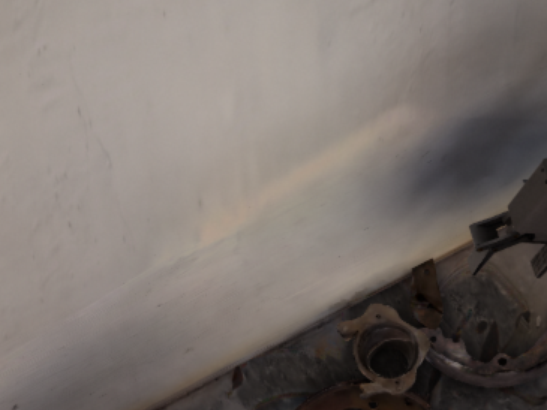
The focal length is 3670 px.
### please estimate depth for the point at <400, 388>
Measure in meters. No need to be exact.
4.5

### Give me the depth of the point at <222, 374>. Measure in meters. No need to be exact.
4.5

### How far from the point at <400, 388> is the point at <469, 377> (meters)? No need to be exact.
0.1

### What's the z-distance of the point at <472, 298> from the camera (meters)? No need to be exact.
4.6

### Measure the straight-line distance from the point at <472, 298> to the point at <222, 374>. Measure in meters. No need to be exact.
0.3

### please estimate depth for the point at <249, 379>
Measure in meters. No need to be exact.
4.5

